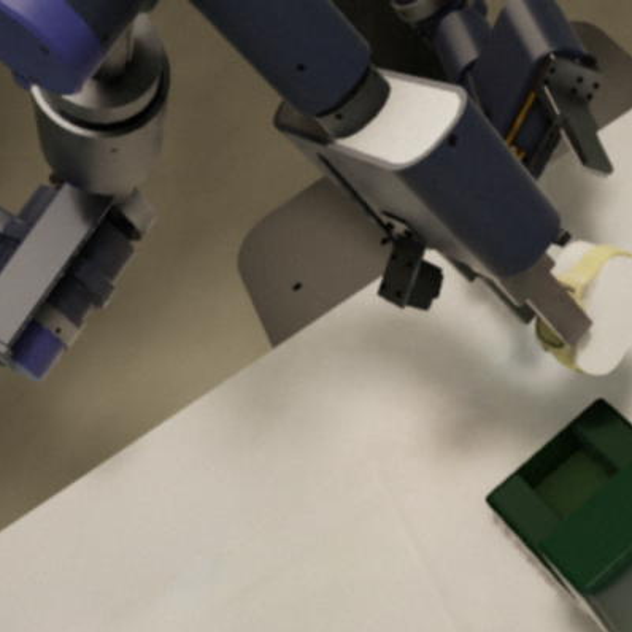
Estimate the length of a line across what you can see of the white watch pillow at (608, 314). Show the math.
Actual span ≈ 7.0 cm
Edges: (591, 374), (625, 256)
Span in pixels = √((625 - 591)² + (374 - 256)²) = 123 px
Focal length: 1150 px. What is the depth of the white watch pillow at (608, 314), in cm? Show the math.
Distance from the camera = focal length · actual span / span in pixels = 1150 · 7.0 / 123 = 65.4 cm
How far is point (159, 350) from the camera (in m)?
2.12
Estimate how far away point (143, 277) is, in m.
2.25
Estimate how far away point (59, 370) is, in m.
2.21
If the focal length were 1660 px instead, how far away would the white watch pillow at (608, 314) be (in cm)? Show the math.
Distance from the camera = focal length · actual span / span in pixels = 1660 · 7.0 / 123 = 94.5 cm
